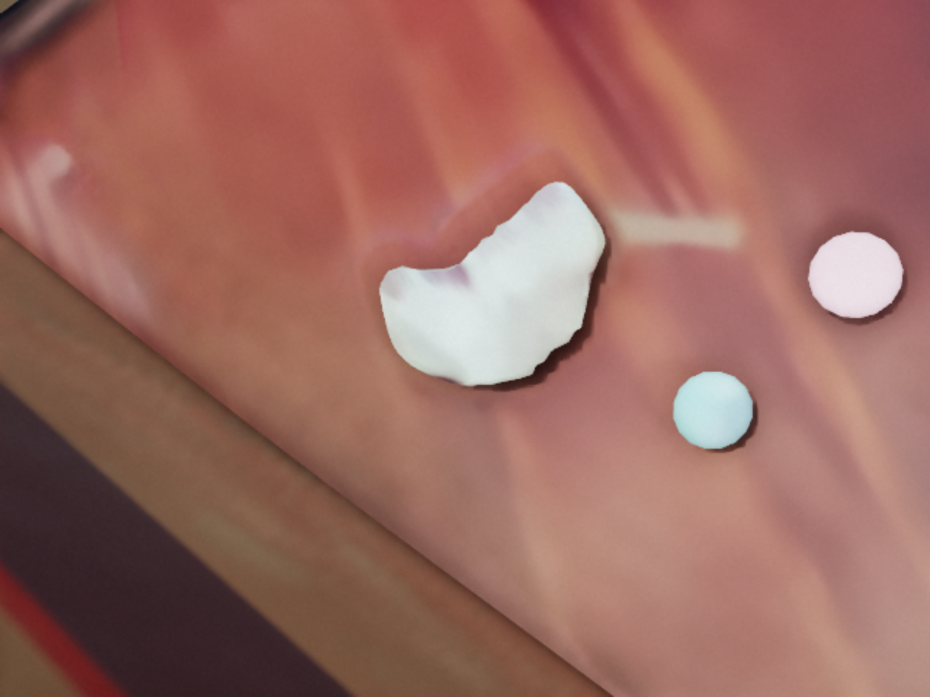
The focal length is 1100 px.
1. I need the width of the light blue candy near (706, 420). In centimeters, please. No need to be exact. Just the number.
2
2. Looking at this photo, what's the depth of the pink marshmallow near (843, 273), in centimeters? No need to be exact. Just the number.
32
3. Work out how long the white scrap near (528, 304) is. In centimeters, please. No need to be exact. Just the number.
8
